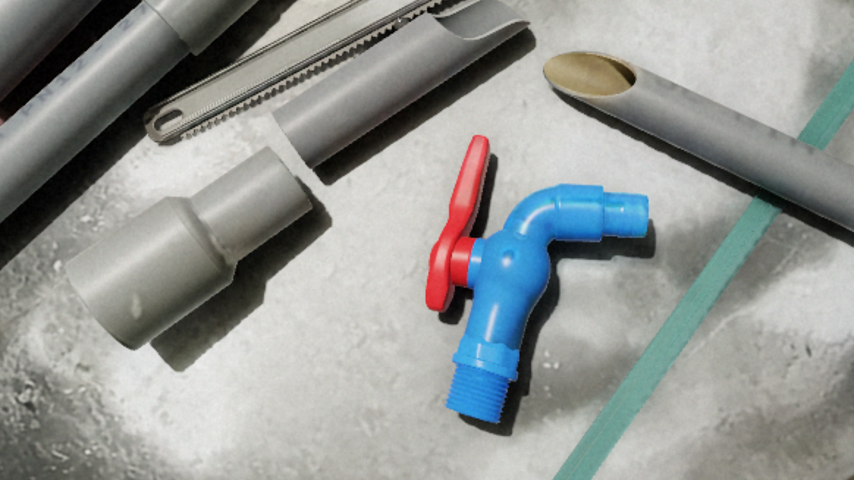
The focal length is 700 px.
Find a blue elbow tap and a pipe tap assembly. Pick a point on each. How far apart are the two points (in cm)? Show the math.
Blue elbow tap: at (508, 278), depth ~ 24.9 cm
Pipe tap assembly: at (190, 19), depth ~ 28.4 cm
Gap across the image ~ 16.1 cm
Depth gap = 28.4 - 24.9 = 3.5 cm
Total distance = sqrt(gap across the image**2 + depth gap**2) = sqrt(16.1**2 + 3.5**2) = 16.5 cm
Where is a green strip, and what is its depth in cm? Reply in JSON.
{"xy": [700, 294], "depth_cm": 26.8}
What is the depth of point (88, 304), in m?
0.241
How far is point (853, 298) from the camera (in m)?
0.265
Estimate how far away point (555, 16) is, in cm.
30.2
